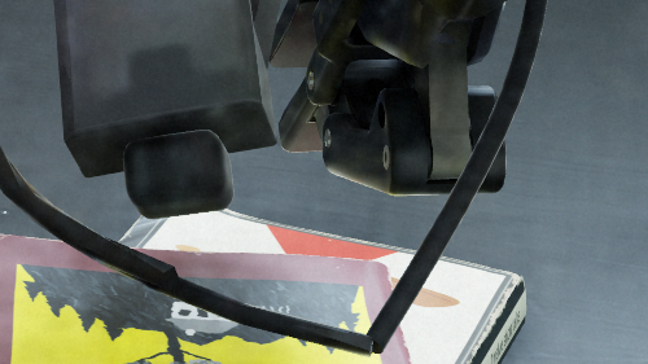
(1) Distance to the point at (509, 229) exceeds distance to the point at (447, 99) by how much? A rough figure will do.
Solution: I'd say 21 centimetres.
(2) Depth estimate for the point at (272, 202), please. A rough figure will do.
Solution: Around 87 centimetres.
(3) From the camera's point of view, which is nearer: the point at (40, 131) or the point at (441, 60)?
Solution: The point at (441, 60) is the nearer one.
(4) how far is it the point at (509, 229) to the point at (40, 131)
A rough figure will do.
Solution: It comes to 15 centimetres.
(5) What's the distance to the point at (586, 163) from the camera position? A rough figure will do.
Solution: Depth: 91 centimetres.
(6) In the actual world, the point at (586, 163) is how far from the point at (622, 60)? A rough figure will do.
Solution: Roughly 9 centimetres in a straight line.
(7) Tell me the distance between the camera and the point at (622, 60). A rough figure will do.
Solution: Depth: 99 centimetres.
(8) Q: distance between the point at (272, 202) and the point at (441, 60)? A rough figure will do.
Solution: Around 22 centimetres.
